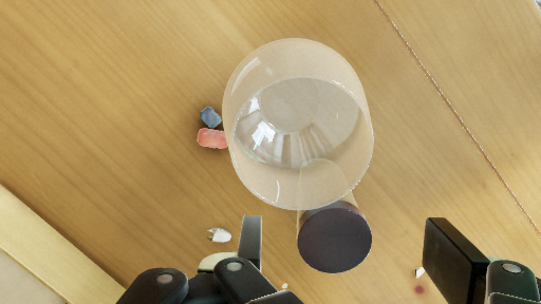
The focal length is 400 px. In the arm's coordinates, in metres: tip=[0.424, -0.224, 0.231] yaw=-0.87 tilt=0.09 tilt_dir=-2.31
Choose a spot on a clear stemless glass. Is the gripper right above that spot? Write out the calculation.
Clear stemless glass: at (310, 147)
Going straight down, the gripper lands at: (309, 136)
Error right in the image ~ 0.000 m
Error up in the image ~ -0.006 m
Image right, in the arm's axes = (cos(yaw), sin(yaw)) = (cos(-0.87), sin(-0.87)) = (0.645, -0.764)
Image up, in the arm's axes = (-sin(yaw), cos(yaw)) = (0.764, 0.645)
Move = error right * image right + error up * image up = 0.000 * (0.645, -0.764) + (-0.006) * (0.764, 0.645) = (-0.005, -0.004) m
New position = tip + move = (0.424, -0.224) + (-0.005, -0.004) = (0.419, -0.228) m
Length of the move = sqrt((-0.005)**2 + (-0.004)**2) = 0.006 m
Lined up (within 0.02 m)? 0.006 < 0.02, so yes
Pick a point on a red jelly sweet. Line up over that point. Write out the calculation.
Red jelly sweet: at (213, 138)
Going straight down, the gripper lands at: (309, 136)
Error right in the image ~ -0.069 m
Error up in the image ~ -0.002 m
Image right, in the arm's axes = (cos(yaw), sin(yaw)) = (cos(-0.87), sin(-0.87)) = (0.645, -0.764)
Image up, in the arm's axes = (-sin(yaw), cos(yaw)) = (0.764, 0.645)
Move = error right * image right + error up * image up = -0.069 * (0.645, -0.764) + (-0.002) * (0.764, 0.645) = (-0.046, 0.051) m
New position = tip + move = (0.424, -0.224) + (-0.046, 0.051) = (0.378, -0.173) m
Length of the move = sqrt((-0.046)**2 + 0.051**2) = 0.069 m
Already lined up (within 0.02 m)? 0.069 >= 0.02, so no
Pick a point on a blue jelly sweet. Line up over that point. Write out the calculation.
Blue jelly sweet: at (207, 112)
Going straight down, the gripper lands at: (309, 136)
Error right in the image ~ -0.074 m
Error up in the image ~ 0.015 m
Image right, in the arm's axes = (cos(yaw), sin(yaw)) = (cos(-0.87), sin(-0.87)) = (0.645, -0.764)
Image up, in the arm's axes = (-sin(yaw), cos(yaw)) = (0.764, 0.645)
Move = error right * image right + error up * image up = -0.074 * (0.645, -0.764) + 0.015 * (0.764, 0.645) = (-0.036, 0.066) m
New position = tip + move = (0.424, -0.224) + (-0.036, 0.066) = (0.388, -0.158) m
Length of the move = sqrt((-0.036)**2 + 0.066**2) = 0.075 m
Already lined up (within 0.02 m)? 0.075 >= 0.02, so no
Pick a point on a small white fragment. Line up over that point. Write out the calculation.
Small white fragment: at (221, 238)
Going straight down, the gripper lands at: (309, 136)
Error right in the image ~ -0.068 m
Error up in the image ~ -0.091 m
Image right, in the arm's axes = (cos(yaw), sin(yaw)) = (cos(-0.87), sin(-0.87)) = (0.645, -0.764)
Image up, in the arm's axes = (-sin(yaw), cos(yaw)) = (0.764, 0.645)
Move = error right * image right + error up * image up = -0.068 * (0.645, -0.764) + (-0.091) * (0.764, 0.645) = (-0.113, -0.007) m
New position = tip + move = (0.424, -0.224) + (-0.113, -0.007) = (0.311, -0.231) m
Length of the move = sqrt((-0.113)**2 + (-0.007)**2) = 0.113 m
Already lined up (within 0.02 m)? 0.113 >= 0.02, so no
